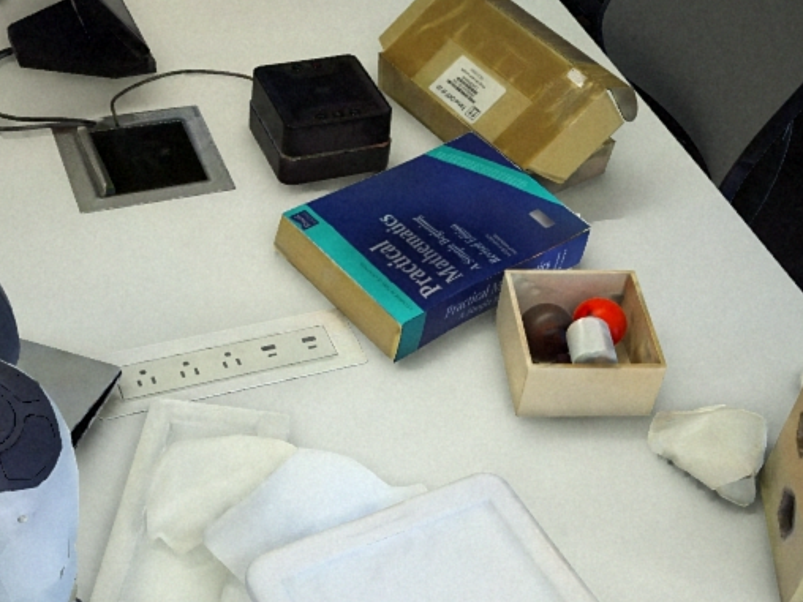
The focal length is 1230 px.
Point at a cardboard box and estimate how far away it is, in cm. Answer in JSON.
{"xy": [441, 78], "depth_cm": 131.6}
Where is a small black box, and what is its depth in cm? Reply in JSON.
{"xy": [335, 97], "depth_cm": 125.6}
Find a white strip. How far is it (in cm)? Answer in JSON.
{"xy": [247, 361], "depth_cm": 108.6}
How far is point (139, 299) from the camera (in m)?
1.130
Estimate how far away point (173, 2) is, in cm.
149.3
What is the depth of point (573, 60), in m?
1.261
